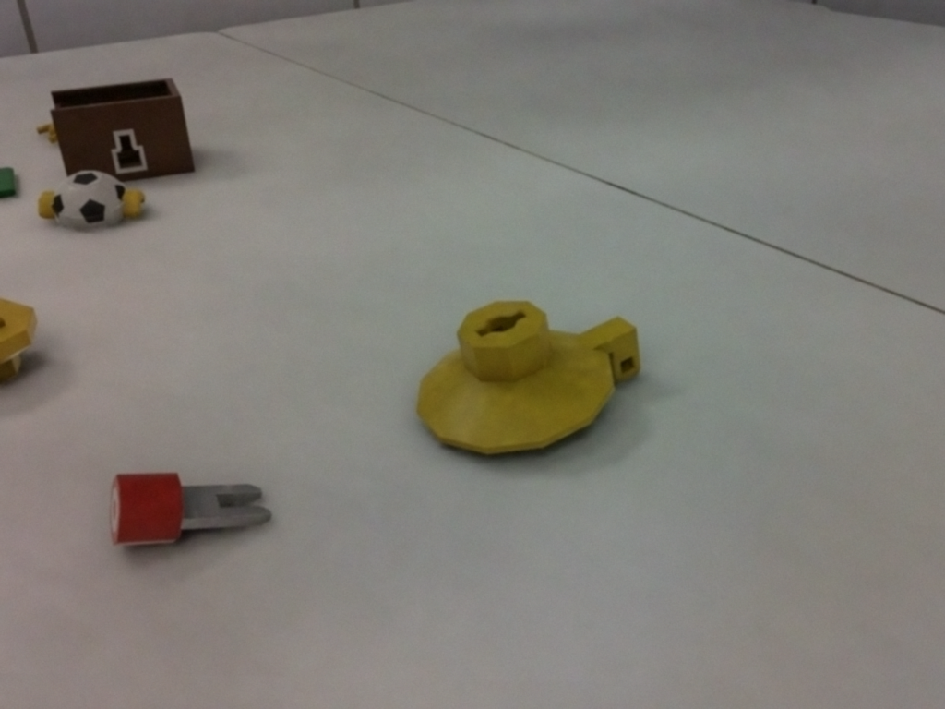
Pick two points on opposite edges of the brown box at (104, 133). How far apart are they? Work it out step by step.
Physical size: about 7.8 cm
Edge pixels: (57, 139), (186, 125)
Size in the image = sqrt((186 - 57)^2 + (139 - 125)^2) = 130 px
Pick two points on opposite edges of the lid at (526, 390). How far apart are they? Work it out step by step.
Physical size: about 5.1 cm
Edge pixels: (517, 450), (540, 310)
Size in the image = sqrt((540 - 517)^2 + (450 - 310)^2) = 142 px
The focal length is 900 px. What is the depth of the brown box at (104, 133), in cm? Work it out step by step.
Depth = focal length * physical size / size in the image = 900 * 7.8 / 130 = 54.0 cm
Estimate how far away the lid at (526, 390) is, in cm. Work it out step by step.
Depth = focal length * physical size / size in the image = 900 * 5.1 / 142 = 32.3 cm
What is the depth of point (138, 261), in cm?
47.0
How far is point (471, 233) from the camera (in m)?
0.492
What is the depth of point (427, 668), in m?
0.233
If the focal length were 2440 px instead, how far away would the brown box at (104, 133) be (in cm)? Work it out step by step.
Depth = focal length * physical size / size in the image = 2440 * 7.8 / 130 = 146.4 cm
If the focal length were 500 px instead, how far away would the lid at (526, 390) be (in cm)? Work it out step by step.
Depth = focal length * physical size / size in the image = 500 * 5.1 / 142 = 18.0 cm
